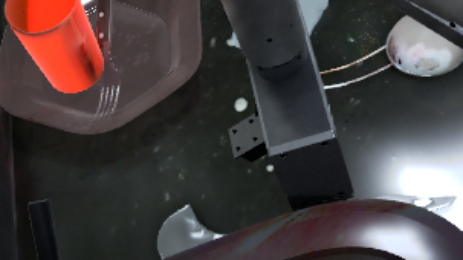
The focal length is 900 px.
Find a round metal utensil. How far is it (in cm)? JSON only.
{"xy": [414, 52], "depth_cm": 84.3}
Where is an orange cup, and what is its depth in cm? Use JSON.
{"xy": [58, 52], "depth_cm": 87.4}
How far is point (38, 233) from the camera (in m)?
0.609
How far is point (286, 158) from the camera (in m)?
0.567
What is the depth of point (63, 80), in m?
0.918
